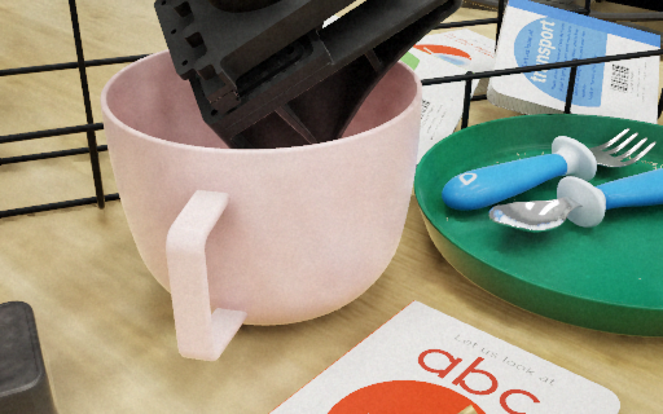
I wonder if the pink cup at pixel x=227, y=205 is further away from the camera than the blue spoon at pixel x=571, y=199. no
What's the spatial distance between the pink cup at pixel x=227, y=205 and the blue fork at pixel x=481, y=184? 6.2 inches
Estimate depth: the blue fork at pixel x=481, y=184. 15.1 inches
